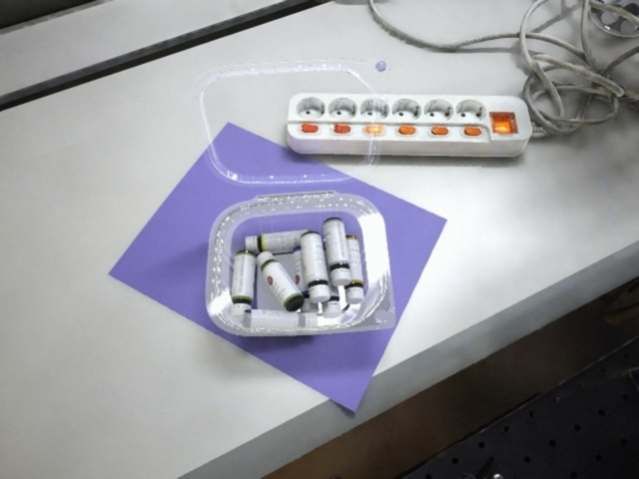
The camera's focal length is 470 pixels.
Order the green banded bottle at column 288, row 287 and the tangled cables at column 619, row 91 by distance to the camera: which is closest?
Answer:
The green banded bottle is closer.
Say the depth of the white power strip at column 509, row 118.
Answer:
0.617m.
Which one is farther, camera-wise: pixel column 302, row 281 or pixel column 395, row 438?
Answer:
The farther one is pixel column 395, row 438.
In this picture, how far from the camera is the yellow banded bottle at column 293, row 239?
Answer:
Estimated at 0.548m.
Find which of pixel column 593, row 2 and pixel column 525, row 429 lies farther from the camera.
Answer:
Pixel column 593, row 2, I'd say.
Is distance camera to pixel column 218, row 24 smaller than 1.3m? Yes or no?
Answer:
yes
